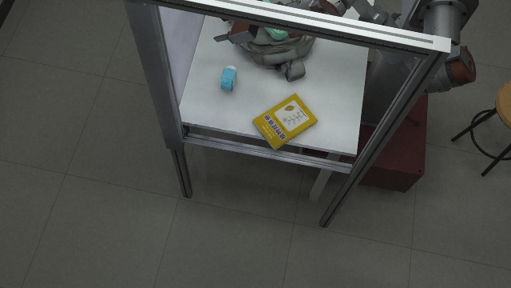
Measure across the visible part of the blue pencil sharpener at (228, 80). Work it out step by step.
True size ≈ 9.9 cm
Endpoints: (228, 65), (228, 91)
Size in pixels = 91 - 65 = 26 px
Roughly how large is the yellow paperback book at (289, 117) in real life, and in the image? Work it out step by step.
True size ≈ 21.3 cm
Endpoints: (262, 135), (306, 106)
Size in pixels = √((306 - 262)² + (135 - 106)²) = 53 px
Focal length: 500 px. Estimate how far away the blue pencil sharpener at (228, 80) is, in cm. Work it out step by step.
Depth = focal length × true size / size in pixels = 500 × 9.9 / 26 = 190.4 cm
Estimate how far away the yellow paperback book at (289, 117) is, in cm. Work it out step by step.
Depth = focal length × true size / size in pixels = 500 × 21.3 / 53 = 200.9 cm
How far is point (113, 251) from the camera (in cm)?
240.8
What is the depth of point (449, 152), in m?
2.71
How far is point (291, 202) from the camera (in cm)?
255.1
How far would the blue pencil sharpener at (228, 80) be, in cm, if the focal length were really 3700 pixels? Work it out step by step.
Depth = focal length × true size / size in pixels = 3700 × 9.9 / 26 = 1408.8 cm
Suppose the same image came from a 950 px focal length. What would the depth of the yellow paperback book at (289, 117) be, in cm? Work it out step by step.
Depth = focal length × true size / size in pixels = 950 × 21.3 / 53 = 381.8 cm
